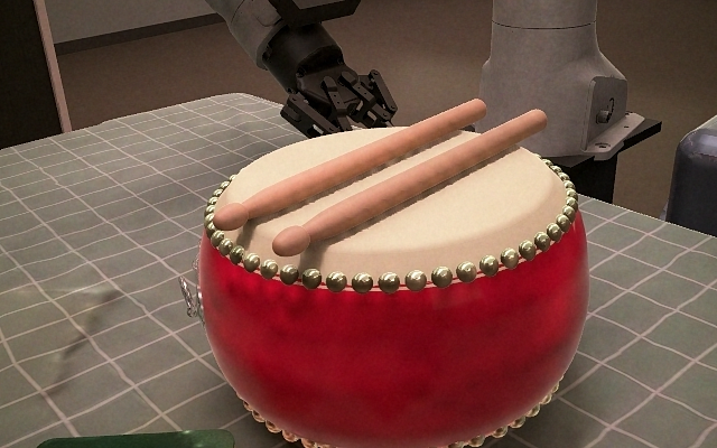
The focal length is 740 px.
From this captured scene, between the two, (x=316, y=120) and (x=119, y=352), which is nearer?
(x=119, y=352)

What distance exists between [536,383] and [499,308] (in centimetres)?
5.7

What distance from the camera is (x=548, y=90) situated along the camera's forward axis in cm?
79.1

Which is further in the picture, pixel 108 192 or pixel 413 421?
pixel 108 192

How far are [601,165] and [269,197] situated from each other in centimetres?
56.9

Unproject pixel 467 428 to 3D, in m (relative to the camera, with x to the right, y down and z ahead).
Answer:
(0.057, 0.106, 0.386)

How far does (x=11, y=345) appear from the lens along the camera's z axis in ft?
1.770

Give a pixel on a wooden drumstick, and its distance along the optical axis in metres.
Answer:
[288,190], 0.404 metres

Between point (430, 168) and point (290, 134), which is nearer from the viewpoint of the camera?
point (430, 168)

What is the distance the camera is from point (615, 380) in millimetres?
473

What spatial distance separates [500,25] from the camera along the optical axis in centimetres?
79.8

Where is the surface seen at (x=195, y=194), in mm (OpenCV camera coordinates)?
(-172, -31, 785)

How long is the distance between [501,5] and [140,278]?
18.27 inches

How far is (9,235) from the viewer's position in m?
0.720

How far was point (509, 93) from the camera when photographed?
810 millimetres

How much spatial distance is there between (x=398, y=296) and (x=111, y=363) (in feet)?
0.841

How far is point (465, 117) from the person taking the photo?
1.672 ft

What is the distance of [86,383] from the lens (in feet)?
1.623
